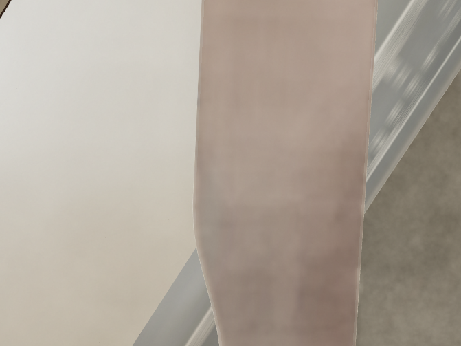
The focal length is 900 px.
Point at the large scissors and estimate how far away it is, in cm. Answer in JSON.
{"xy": [277, 44], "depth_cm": 11.0}
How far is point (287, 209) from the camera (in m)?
0.11
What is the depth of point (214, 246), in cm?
11.3
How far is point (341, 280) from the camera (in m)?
0.11
